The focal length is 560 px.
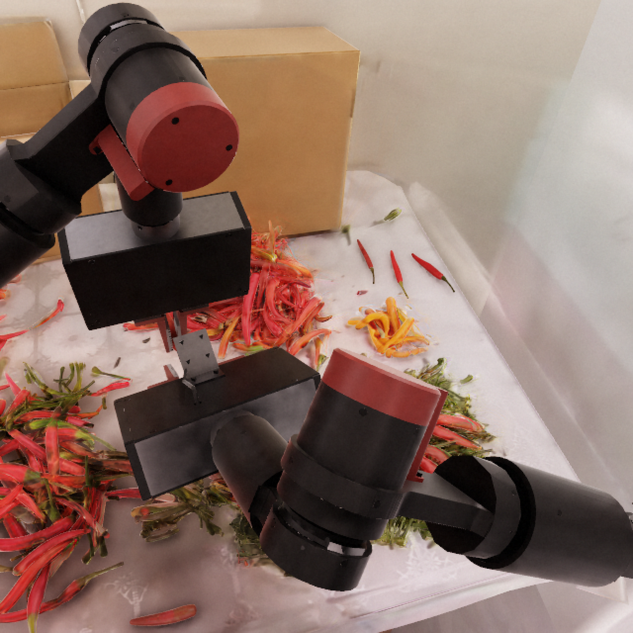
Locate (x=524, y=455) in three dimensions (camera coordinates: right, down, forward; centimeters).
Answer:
(22.6, 15.1, 60.2)

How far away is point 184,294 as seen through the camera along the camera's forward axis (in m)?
0.47

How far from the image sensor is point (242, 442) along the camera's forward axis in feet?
1.06

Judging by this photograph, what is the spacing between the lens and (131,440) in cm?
35.4

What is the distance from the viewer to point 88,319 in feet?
1.48

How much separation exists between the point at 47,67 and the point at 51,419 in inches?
18.85

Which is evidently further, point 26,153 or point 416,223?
point 416,223

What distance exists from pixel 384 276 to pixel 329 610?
0.45 meters

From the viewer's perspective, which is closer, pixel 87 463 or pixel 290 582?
pixel 290 582

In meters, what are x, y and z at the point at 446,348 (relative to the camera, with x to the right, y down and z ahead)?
(0.165, 0.041, 0.705)

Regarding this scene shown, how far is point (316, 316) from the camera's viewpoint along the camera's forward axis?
2.348ft

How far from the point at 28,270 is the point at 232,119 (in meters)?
0.60

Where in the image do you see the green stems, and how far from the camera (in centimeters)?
[150,523], 51.9 centimeters

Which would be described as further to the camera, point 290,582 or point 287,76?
point 287,76

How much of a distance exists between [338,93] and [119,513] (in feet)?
1.78

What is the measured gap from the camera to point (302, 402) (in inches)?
15.66

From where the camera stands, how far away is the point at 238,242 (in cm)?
44.2

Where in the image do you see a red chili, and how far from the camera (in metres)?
[143, 620], 0.461 metres

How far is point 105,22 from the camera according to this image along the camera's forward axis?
0.948 feet
